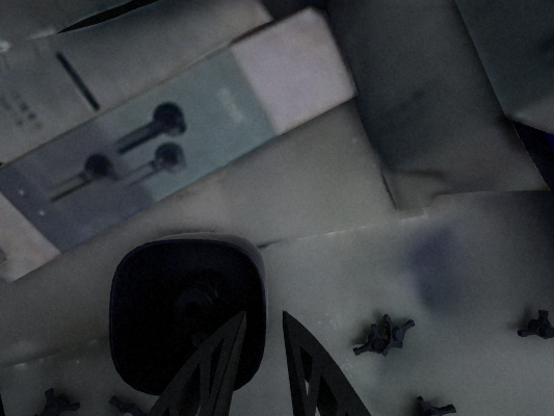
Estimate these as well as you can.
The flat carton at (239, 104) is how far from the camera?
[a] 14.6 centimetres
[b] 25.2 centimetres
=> [a] 14.6 centimetres
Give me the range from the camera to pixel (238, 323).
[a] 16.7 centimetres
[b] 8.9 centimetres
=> [b] 8.9 centimetres
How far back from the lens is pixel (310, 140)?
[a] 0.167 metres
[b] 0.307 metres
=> [a] 0.167 metres
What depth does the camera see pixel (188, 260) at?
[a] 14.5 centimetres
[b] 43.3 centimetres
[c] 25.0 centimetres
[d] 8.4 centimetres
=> [a] 14.5 centimetres
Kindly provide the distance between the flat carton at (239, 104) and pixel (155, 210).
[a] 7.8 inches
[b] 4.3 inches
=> [b] 4.3 inches
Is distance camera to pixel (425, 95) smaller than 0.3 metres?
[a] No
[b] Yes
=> [b] Yes
